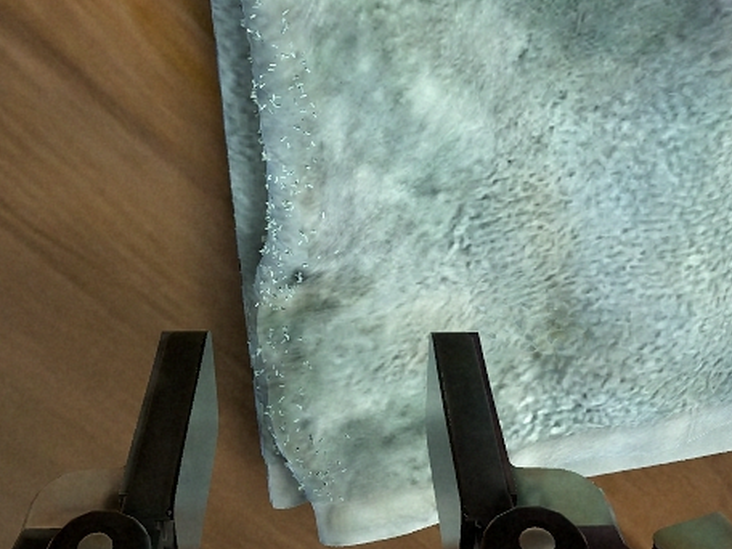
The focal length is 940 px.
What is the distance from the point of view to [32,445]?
0.768ft

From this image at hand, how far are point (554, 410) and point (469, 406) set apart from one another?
11.5cm

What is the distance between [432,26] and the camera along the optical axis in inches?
6.46

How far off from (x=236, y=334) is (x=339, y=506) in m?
0.048

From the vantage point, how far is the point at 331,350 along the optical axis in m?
0.213

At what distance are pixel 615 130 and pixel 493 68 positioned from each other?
0.033 metres

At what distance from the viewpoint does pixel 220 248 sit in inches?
8.39

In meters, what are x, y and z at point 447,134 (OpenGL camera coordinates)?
(0.016, 0.028, -0.183)

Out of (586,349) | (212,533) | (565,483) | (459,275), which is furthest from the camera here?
(212,533)

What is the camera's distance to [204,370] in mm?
140

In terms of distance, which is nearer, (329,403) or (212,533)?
(329,403)

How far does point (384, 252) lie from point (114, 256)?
0.200 ft

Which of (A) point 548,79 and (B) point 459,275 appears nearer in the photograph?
(A) point 548,79

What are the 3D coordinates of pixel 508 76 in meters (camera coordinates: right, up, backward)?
(0.028, 0.038, -0.181)

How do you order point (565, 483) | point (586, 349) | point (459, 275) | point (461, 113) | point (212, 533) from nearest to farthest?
point (565, 483) < point (461, 113) < point (459, 275) < point (586, 349) < point (212, 533)

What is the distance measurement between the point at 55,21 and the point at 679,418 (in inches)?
7.11

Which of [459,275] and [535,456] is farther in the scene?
[535,456]

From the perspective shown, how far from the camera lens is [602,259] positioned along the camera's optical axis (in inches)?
8.47

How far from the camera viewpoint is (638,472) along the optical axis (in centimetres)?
29.1

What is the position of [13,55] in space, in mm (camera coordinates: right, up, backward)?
(-69, 43, -178)

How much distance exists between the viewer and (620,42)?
0.593ft

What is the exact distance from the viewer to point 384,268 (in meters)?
0.203

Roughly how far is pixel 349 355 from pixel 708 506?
15.7 cm
